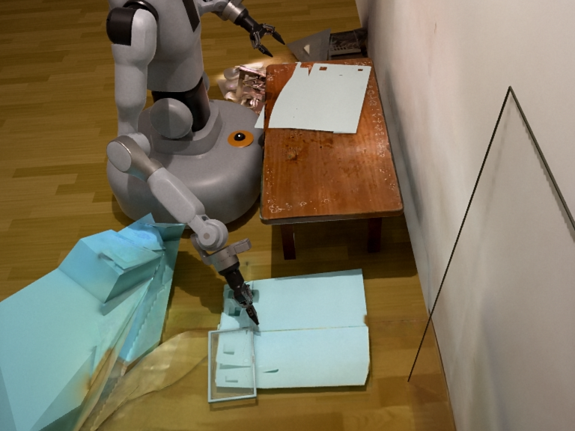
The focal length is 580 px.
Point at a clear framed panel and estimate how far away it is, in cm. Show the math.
Location: (225, 369)
Endpoints: (208, 366), (255, 363)
Size in the image = √((255 − 208)² + (366 − 363)²) = 47 px
True size ≈ 13.8 cm
Distance = focal length × true size ÷ size in the image = 580 × 13.8 ÷ 47 = 170.3 cm
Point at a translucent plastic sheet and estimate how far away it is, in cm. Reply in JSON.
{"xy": [148, 373], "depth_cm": 170.8}
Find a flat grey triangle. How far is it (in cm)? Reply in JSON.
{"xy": [311, 46], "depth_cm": 288.0}
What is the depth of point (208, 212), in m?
1.988
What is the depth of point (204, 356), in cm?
173.7
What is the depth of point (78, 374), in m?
1.515
